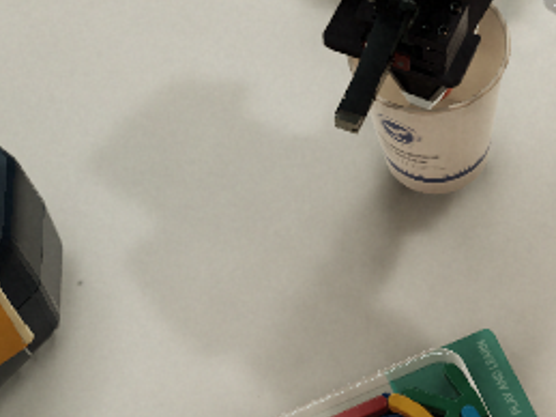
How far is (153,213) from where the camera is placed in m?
0.733

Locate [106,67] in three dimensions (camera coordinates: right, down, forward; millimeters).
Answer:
(-89, -73, 782)

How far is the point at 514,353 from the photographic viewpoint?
2.191ft

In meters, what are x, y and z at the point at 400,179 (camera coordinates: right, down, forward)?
(0.060, -0.014, 0.719)

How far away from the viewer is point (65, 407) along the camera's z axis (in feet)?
2.253

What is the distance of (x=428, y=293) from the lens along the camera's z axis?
69.0 cm

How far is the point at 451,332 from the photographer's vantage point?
678mm

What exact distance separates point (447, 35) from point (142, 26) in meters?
0.261

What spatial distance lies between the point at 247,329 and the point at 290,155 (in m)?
0.097

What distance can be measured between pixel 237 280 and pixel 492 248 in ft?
0.404

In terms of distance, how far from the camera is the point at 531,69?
0.746m

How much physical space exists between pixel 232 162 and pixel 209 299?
0.077 metres

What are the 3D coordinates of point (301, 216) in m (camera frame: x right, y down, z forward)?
(0.012, 0.004, 0.721)

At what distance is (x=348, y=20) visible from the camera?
1.985ft

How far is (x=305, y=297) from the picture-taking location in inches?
27.47

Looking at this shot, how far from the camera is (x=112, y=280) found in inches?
28.23
